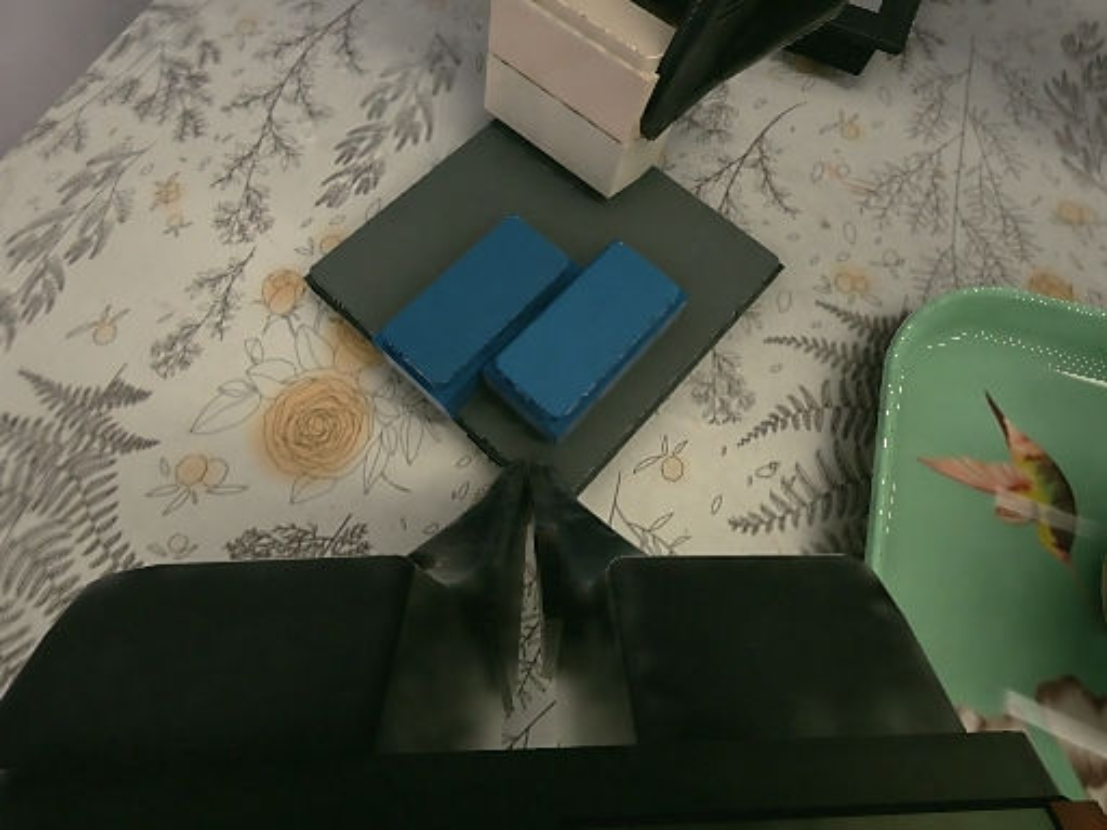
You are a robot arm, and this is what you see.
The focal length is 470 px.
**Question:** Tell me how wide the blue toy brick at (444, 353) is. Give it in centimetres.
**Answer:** 2.9 centimetres

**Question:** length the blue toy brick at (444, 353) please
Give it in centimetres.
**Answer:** 6.3 centimetres

